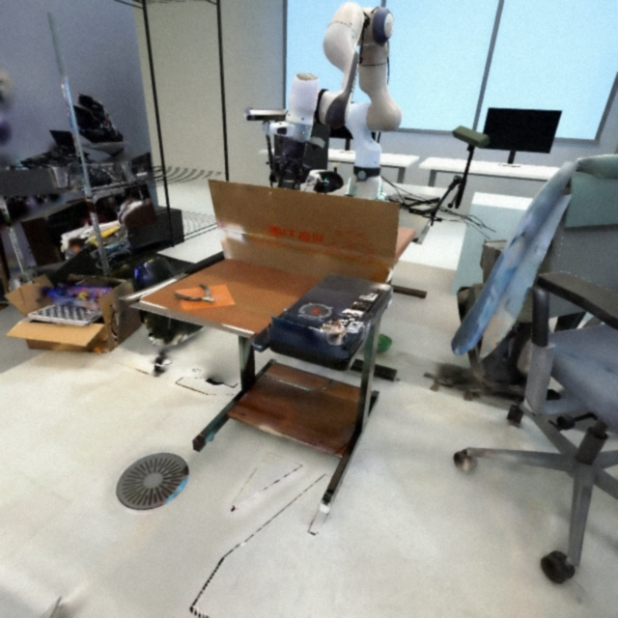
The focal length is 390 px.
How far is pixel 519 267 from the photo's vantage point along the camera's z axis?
1142 mm

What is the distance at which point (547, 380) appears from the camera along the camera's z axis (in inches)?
42.26

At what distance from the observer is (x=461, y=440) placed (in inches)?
60.89

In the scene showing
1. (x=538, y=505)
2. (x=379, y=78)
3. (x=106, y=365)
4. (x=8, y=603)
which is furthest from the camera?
(x=106, y=365)

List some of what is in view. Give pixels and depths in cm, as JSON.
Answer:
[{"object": "jacket", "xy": [535, 246], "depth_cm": 110.4}, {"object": "swivel chair", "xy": [589, 351], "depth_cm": 111.1}, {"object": "rectangular container", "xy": [60, 314], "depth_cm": 193.4}, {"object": "open cardboard box", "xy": [96, 335], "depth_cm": 192.9}, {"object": "brown cardboard", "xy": [300, 224], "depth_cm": 116.6}]

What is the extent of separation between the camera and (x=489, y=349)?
4.144 ft

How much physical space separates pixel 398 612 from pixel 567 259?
1066 millimetres

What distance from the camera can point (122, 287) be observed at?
202.7 centimetres

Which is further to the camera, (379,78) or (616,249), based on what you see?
(379,78)

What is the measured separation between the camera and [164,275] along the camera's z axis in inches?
78.44

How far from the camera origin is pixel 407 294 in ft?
8.823

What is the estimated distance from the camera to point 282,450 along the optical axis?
1.465 m

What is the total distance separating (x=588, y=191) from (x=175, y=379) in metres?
1.688

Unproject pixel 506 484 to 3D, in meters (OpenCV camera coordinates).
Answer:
(0.687, 0.610, 1.373)

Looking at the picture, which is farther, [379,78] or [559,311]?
[379,78]

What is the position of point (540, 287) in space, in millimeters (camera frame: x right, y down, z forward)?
(592, -56, 1010)

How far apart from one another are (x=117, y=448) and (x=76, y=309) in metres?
0.888

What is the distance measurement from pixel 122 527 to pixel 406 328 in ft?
5.580
